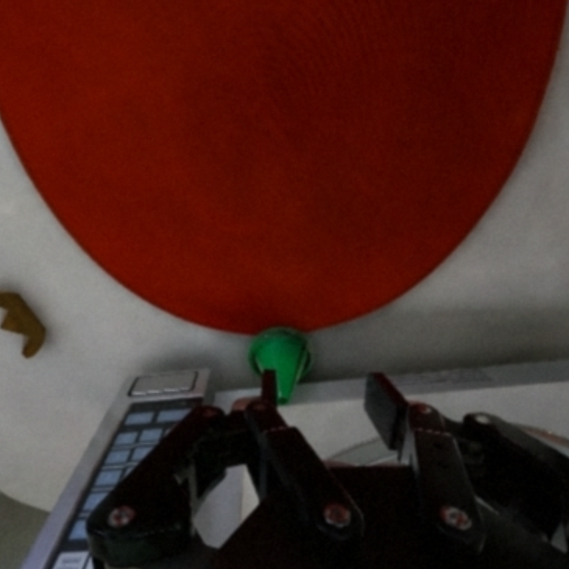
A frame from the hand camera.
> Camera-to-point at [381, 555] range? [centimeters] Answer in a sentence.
The point at [381, 555] sits 5.8 cm from the camera.
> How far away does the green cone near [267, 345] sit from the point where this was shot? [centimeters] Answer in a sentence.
In this image, the depth of the green cone near [267, 345] is roughly 31.8 cm.
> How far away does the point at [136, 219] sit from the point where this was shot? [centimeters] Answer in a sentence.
The range from the camera to the point at [136, 219] is 27.7 cm.
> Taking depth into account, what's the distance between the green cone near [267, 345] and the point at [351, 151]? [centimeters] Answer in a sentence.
The real-world distance between the green cone near [267, 345] and the point at [351, 151] is approximately 17.8 cm.
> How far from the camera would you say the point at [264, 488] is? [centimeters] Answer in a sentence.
In this image, the depth of the point at [264, 488] is roughly 9.1 cm.
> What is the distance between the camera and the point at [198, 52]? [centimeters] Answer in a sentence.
The photo places the point at [198, 52] at a depth of 24.0 cm.
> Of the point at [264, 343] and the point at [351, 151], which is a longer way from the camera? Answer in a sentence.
Of the pair the point at [264, 343] and the point at [351, 151], the one farther out is the point at [264, 343].
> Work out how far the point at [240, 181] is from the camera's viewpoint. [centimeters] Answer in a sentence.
Relative to the camera, the point at [240, 181] sits at a depth of 27.0 cm.
